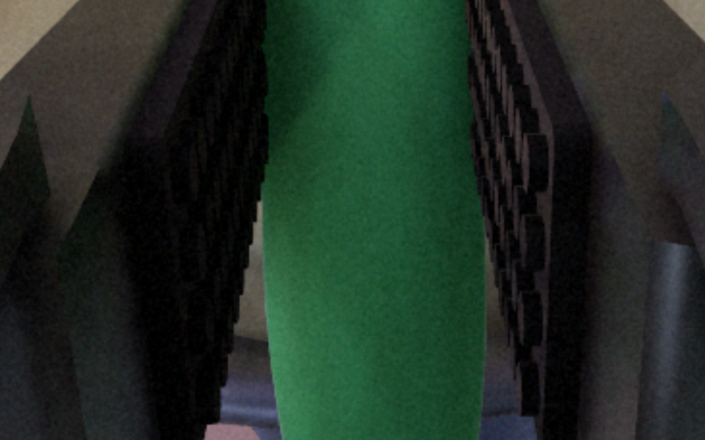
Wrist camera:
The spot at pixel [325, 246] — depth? 10.7 centimetres.
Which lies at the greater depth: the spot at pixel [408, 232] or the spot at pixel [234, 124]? The spot at pixel [408, 232].
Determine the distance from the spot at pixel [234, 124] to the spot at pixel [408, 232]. 2.6 centimetres.
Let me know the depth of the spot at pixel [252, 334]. 18.7 centimetres.
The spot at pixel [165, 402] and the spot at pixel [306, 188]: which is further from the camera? The spot at pixel [306, 188].
